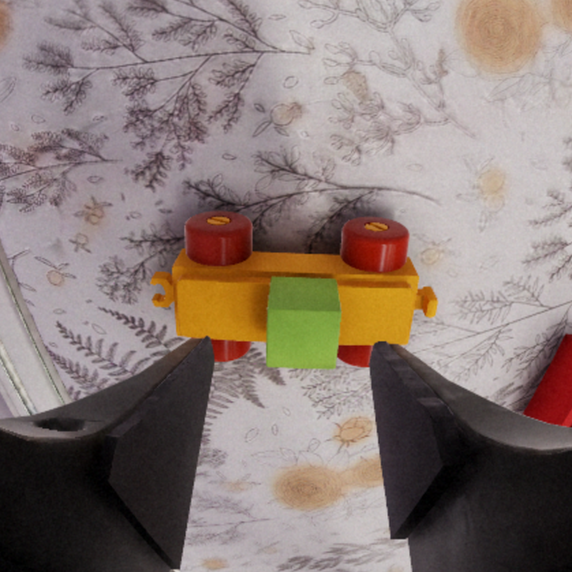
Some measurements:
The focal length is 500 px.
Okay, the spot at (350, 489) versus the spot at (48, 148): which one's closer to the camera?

The spot at (48, 148), it seems.

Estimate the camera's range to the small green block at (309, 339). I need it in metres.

Depth: 0.172 m.

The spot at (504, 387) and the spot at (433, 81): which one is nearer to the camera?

The spot at (433, 81), I think.

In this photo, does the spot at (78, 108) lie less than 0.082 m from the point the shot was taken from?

no

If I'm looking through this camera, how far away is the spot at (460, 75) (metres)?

The spot at (460, 75) sits about 0.179 m away.

